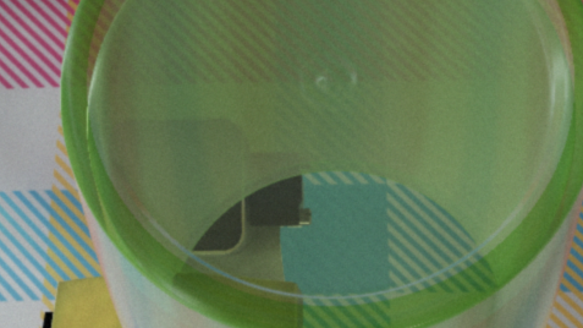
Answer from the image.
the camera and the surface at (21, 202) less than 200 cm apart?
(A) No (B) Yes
B
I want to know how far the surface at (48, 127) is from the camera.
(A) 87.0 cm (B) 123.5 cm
A
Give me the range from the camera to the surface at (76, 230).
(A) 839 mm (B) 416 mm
A
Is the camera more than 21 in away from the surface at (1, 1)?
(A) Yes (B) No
A
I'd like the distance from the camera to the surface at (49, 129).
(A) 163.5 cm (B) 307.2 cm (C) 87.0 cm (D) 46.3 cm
C
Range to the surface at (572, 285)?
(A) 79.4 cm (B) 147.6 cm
A
